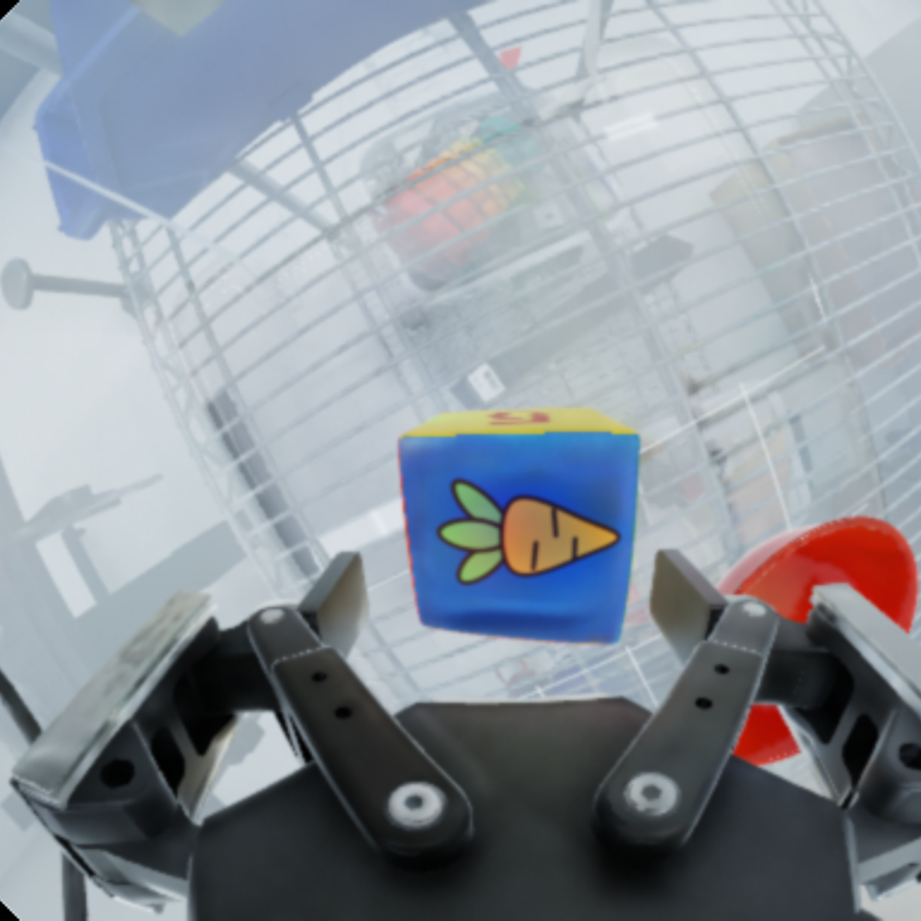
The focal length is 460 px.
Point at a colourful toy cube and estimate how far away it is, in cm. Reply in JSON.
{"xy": [492, 567], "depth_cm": 14.7}
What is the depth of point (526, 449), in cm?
14.1
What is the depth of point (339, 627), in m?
0.103
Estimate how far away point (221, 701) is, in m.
0.075
